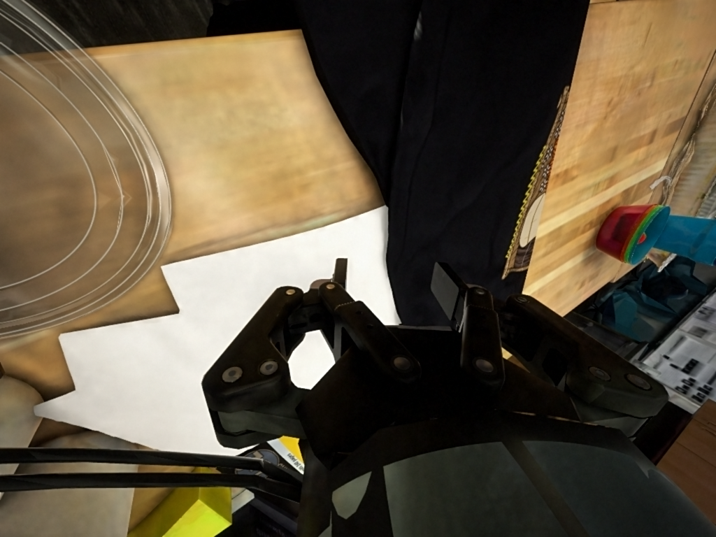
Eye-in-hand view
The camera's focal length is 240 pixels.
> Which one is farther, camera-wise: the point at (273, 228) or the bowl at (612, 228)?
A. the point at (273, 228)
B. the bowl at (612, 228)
B. the bowl at (612, 228)
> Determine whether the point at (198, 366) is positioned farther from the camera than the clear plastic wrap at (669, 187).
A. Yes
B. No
B. No
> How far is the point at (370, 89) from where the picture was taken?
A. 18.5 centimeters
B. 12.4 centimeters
A. 18.5 centimeters
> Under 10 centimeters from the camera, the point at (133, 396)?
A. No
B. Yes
A. No
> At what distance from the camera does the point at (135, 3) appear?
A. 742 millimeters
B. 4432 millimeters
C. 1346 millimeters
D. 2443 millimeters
A. 742 millimeters
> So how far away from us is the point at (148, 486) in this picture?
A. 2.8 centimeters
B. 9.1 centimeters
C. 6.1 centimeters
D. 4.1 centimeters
B. 9.1 centimeters
